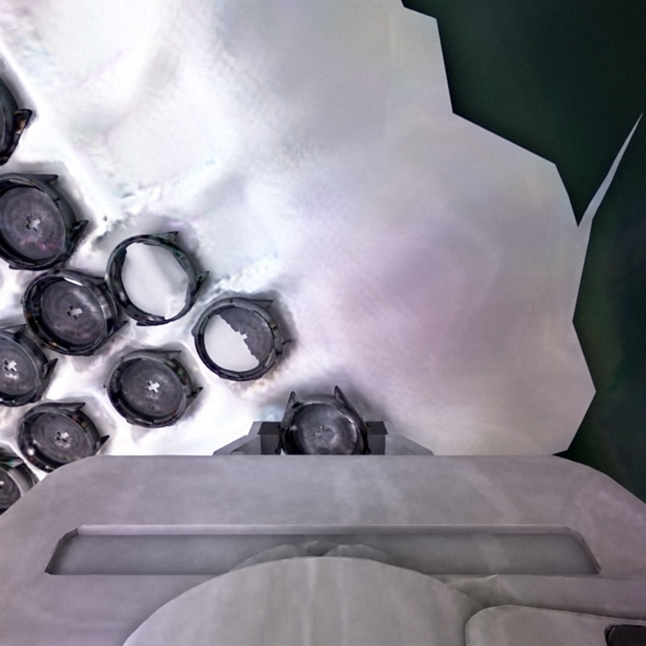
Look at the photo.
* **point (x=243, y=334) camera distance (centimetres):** 18.9
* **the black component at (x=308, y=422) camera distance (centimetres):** 18.4
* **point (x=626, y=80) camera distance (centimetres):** 16.4
